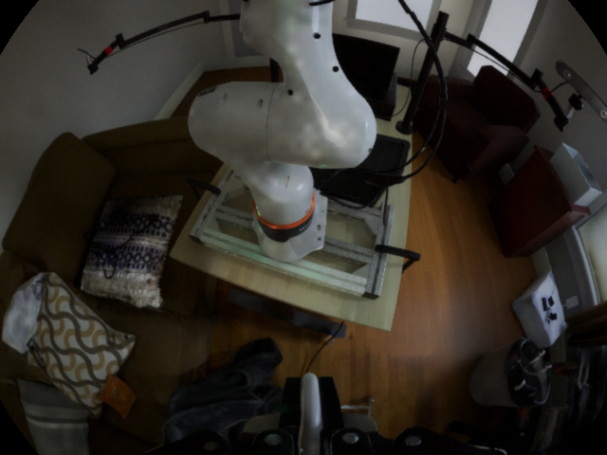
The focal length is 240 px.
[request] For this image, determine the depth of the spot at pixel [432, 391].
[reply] 98.3cm.
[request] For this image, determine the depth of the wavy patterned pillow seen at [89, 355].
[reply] 51.5cm.
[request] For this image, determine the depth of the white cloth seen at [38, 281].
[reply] 50.4cm.
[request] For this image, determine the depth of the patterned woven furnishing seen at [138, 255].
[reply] 71.4cm.
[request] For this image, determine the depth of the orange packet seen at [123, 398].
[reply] 54.8cm.
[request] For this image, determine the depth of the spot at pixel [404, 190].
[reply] 72.1cm.
